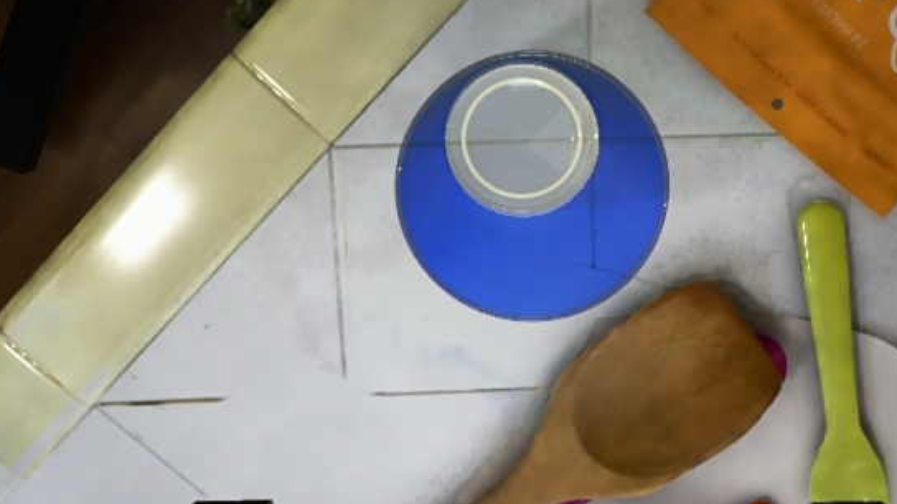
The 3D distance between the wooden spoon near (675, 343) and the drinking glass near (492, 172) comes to 10.6 centimetres.
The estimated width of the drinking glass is 9.1 centimetres.
